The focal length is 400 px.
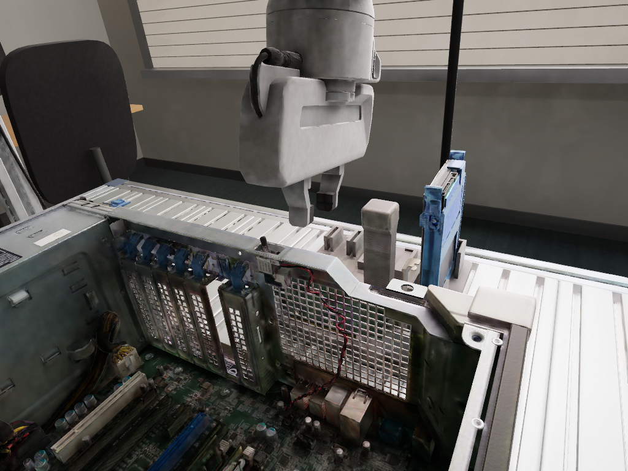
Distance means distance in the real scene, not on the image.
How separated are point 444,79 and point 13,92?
1794mm

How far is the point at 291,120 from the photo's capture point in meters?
0.27

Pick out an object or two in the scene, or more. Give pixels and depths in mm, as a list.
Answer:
- hard drive (441, 253): 428 mm

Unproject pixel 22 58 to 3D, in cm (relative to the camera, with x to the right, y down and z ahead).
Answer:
(-89.4, -54.3, 124.1)

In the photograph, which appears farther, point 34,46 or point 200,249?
point 34,46

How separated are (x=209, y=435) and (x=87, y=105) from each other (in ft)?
5.00

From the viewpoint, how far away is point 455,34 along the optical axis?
3.033ft

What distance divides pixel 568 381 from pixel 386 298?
248 millimetres

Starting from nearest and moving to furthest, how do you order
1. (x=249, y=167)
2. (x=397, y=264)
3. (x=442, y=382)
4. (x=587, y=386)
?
(x=442, y=382) → (x=249, y=167) → (x=587, y=386) → (x=397, y=264)

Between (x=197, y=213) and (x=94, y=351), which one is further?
(x=197, y=213)

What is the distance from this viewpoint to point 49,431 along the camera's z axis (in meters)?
0.34

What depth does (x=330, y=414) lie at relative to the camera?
0.32 m

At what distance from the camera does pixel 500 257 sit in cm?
56.1

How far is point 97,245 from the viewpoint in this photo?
35.8 centimetres

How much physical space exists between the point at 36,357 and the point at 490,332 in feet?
1.13

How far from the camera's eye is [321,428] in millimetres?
327

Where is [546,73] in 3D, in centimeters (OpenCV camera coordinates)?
(103.7, -72.5, 180.8)

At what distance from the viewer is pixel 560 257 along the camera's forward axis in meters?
1.97
